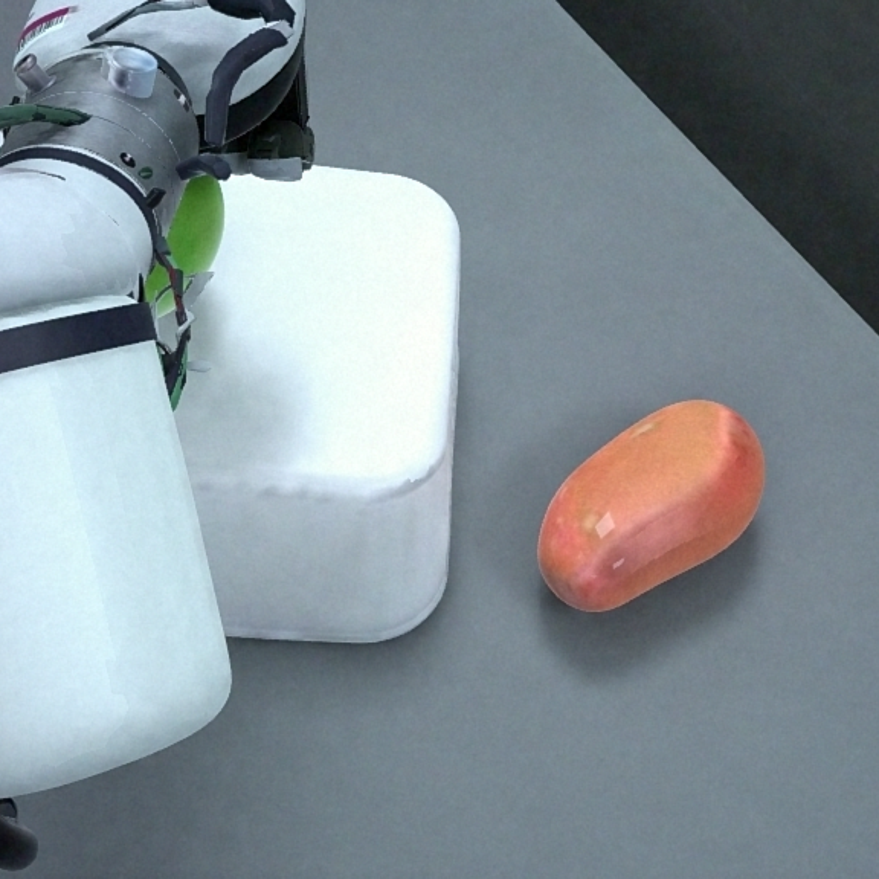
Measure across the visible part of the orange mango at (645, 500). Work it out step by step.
Actual span ≈ 6.6 cm
Opposite edges: (607, 443), (691, 568)
Apparent span = √((691 − 607)² + (568 − 443)²) = 151 px
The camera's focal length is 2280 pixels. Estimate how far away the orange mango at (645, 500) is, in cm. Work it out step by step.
Depth = focal length × actual span / apparent span = 2280 × 6.6 / 151 = 99.7 cm
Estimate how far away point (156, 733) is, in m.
0.39
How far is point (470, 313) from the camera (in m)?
1.10
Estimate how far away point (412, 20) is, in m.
1.22
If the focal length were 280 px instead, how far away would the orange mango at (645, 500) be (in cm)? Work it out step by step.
Depth = focal length × actual span / apparent span = 280 × 6.6 / 151 = 12.2 cm
